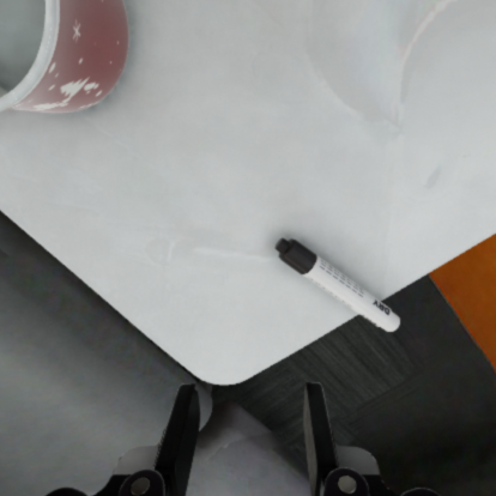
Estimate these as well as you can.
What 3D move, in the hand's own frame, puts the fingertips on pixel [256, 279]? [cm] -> left 0.4 centimetres, down 1.2 centimetres, forward 13.3 centimetres
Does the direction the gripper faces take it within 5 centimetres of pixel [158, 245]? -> no
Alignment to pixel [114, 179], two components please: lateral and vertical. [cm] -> left 9.6 centimetres, up 6.5 centimetres
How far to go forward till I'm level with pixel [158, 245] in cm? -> about 12.8 centimetres
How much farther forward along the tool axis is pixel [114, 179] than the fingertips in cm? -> about 12.6 centimetres
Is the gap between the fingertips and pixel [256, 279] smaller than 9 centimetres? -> no
